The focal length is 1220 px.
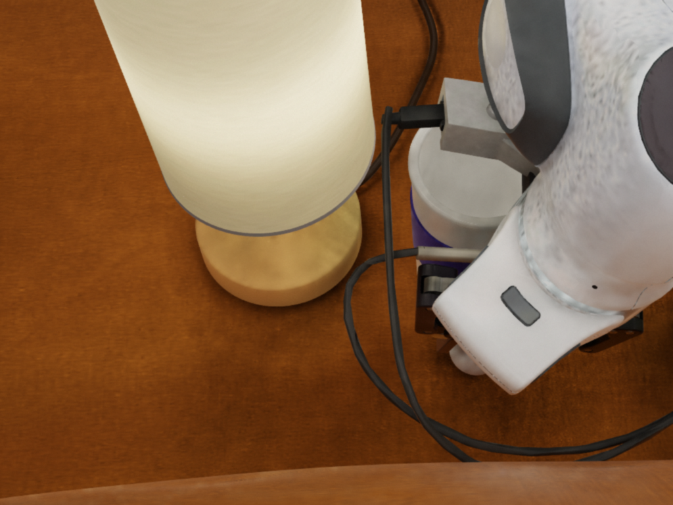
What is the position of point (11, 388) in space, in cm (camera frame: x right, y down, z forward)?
(-23.0, 9.6, 86.6)

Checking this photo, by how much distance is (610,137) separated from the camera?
50.9 centimetres

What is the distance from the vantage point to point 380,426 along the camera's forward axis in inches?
33.02

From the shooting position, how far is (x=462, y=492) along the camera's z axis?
49.5 cm

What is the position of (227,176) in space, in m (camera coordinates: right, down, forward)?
(-0.062, -0.044, 0.702)

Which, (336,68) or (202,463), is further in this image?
(202,463)

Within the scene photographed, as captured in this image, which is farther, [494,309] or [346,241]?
[346,241]

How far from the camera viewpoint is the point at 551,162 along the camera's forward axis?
1.876ft

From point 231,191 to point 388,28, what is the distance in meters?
0.346

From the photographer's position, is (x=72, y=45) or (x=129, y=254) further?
(x=72, y=45)

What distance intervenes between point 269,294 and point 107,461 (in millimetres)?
160

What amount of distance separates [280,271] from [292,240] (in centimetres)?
2.6

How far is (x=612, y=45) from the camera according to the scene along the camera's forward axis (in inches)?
20.55

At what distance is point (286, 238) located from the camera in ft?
2.864

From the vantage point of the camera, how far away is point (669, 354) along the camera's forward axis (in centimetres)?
85.1

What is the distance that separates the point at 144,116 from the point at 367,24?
363mm

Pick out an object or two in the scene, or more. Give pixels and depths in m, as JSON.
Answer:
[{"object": "black cable", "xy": [422, 83], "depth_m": 0.957}]

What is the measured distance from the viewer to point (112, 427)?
84.8cm
